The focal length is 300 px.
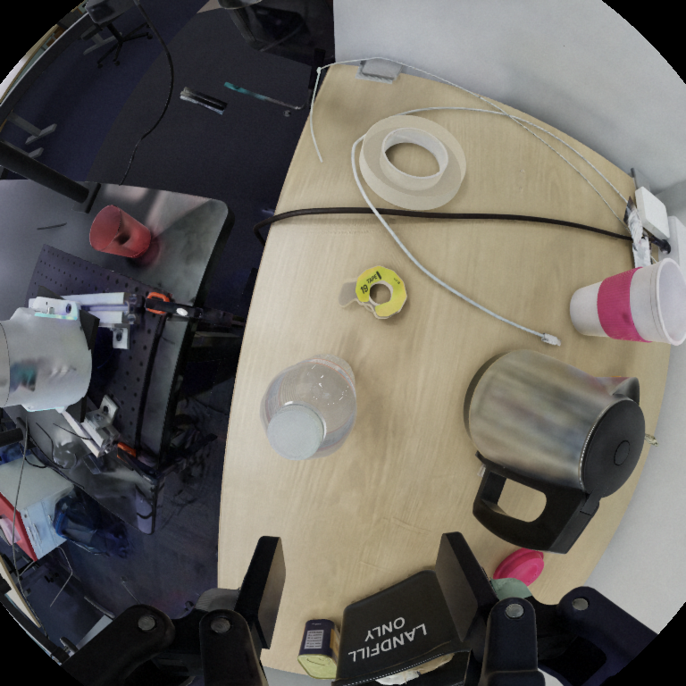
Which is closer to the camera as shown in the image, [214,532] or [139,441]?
[139,441]

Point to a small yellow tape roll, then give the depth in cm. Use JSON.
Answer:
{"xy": [353, 289], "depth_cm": 31.1}

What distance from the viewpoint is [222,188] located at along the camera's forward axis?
1.160m

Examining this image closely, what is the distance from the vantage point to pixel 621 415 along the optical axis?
13.9cm

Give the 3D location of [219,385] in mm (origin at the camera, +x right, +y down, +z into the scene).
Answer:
(-473, 162, 1056)

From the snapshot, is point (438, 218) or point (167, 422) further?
point (167, 422)

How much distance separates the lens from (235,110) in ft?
3.779

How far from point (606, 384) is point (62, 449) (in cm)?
85.2

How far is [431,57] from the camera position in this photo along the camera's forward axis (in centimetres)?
29.1

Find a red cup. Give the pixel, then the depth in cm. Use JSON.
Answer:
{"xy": [122, 237], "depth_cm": 30.9}

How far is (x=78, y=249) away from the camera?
38.2 centimetres

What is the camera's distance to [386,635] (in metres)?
0.237

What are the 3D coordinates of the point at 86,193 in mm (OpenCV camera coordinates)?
(-489, -285, 361)

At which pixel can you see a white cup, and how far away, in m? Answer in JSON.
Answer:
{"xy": [656, 287], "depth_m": 0.161}

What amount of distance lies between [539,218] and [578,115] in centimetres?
25.6

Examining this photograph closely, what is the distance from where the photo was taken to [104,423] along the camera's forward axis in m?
0.352

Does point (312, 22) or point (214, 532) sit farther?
point (214, 532)

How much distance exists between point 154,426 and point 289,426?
0.374 metres

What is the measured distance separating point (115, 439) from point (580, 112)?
0.948 meters

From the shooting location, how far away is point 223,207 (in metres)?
0.376
